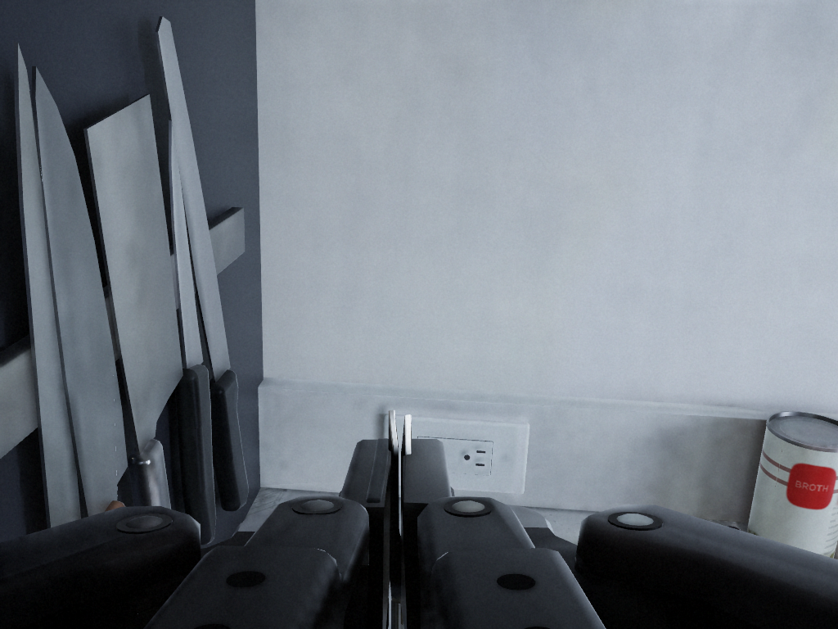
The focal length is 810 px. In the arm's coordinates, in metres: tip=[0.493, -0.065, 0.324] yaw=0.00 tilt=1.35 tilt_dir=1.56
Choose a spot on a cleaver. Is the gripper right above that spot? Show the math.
Cleaver: at (150, 350)
Where the gripper would land: below the image
Offset right in the image ≈ -0.137 m
Offset up in the image ≈ 0.286 m
Image right, in the arm's axes = (cos(yaw), sin(yaw)) = (cos(0.00), sin(0.00)) = (1.000, 0.000)
Image up, in the arm's axes = (-sin(yaw), cos(yaw)) = (0.000, 1.000)
Move = offset right * image right + offset up * image up = -0.137 * (1.000, 0.000) + 0.286 * (0.000, 1.000) = (-0.137, 0.286) m
Goal = tip + move = (0.493, -0.065) + (-0.137, 0.286) = (0.356, 0.221) m
Length of the move = sqrt((-0.137)^2 + 0.286^2) = 0.317 m
Lined up (within 0.02 m)? 0.317 >= 0.02, so no
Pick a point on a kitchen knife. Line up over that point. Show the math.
Kitchen knife: at (195, 399)
Where the gripper would land: below the image
Offset right in the image ≈ -0.129 m
Offset up in the image ≈ 0.336 m
Image right, in the arm's axes = (cos(yaw), sin(yaw)) = (cos(0.00), sin(0.00)) = (1.000, 0.000)
Image up, in the arm's axes = (-sin(yaw), cos(yaw)) = (0.000, 1.000)
Move = offset right * image right + offset up * image up = -0.129 * (1.000, 0.000) + 0.336 * (0.000, 1.000) = (-0.129, 0.336) m
Goal = tip + move = (0.493, -0.065) + (-0.129, 0.336) = (0.364, 0.271) m
Length of the move = sqrt((-0.129)^2 + 0.336^2) = 0.360 m
Lined up already (within 0.02 m)? 0.360 >= 0.02, so no
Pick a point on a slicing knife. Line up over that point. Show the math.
Slicing knife: at (198, 239)
Where the gripper would land: below the image
Offset right in the image ≈ -0.132 m
Offset up in the image ≈ 0.372 m
Image right, in the arm's axes = (cos(yaw), sin(yaw)) = (cos(0.00), sin(0.00)) = (1.000, 0.000)
Image up, in the arm's axes = (-sin(yaw), cos(yaw)) = (0.000, 1.000)
Move = offset right * image right + offset up * image up = -0.132 * (1.000, 0.000) + 0.372 * (0.000, 1.000) = (-0.132, 0.372) m
Goal = tip + move = (0.493, -0.065) + (-0.132, 0.372) = (0.361, 0.307) m
Length of the move = sqrt((-0.132)^2 + 0.372^2) = 0.395 m
Lined up already (within 0.02 m)? 0.395 >= 0.02, so no
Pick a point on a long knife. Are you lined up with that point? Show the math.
Long knife: at (45, 346)
Where the gripper would land: below the image
Offset right in the image ≈ -0.145 m
Offset up in the image ≈ 0.184 m
Image right, in the arm's axes = (cos(yaw), sin(yaw)) = (cos(0.00), sin(0.00)) = (1.000, 0.000)
Image up, in the arm's axes = (-sin(yaw), cos(yaw)) = (0.000, 1.000)
Move = offset right * image right + offset up * image up = -0.145 * (1.000, 0.000) + 0.184 * (0.000, 1.000) = (-0.145, 0.184) m
Goal = tip + move = (0.493, -0.065) + (-0.145, 0.184) = (0.348, 0.119) m
Length of the move = sqrt((-0.145)^2 + 0.184^2) = 0.234 m
Lined up (within 0.02 m)? 0.234 >= 0.02, so no
